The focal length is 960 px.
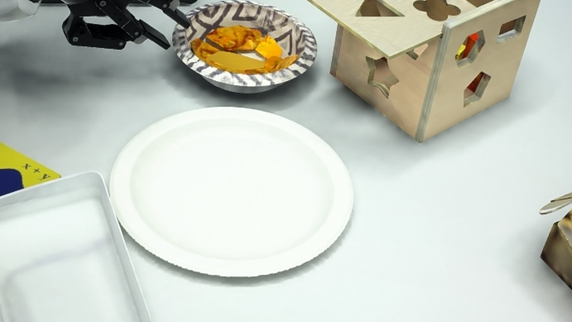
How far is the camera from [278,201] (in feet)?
2.912

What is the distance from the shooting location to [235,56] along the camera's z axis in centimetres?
102.0

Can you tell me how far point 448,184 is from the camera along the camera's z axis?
93.0 cm

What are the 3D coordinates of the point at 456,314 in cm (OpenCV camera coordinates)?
(14.4, 12.9, 81.0)

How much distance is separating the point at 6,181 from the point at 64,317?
5.60 inches

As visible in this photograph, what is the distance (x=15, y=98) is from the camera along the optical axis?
960mm

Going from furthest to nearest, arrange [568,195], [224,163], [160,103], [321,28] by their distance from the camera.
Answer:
[321,28] → [160,103] → [224,163] → [568,195]

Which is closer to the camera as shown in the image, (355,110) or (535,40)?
(355,110)

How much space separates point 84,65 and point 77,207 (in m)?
0.261

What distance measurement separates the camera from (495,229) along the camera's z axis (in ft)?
2.921

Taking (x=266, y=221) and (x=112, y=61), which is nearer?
(x=266, y=221)

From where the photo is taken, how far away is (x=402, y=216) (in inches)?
35.08

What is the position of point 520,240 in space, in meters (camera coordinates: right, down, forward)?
(0.215, 0.073, 0.883)

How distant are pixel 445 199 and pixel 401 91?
12.3 centimetres

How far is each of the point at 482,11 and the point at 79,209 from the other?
1.353 feet

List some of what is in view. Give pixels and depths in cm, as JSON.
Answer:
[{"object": "wooden shape sorter cube", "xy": [355, 1], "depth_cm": 91.4}, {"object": "white plate", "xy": [165, 191], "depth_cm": 88.2}]

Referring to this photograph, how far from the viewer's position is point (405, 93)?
961 mm

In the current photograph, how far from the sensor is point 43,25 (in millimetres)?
1057
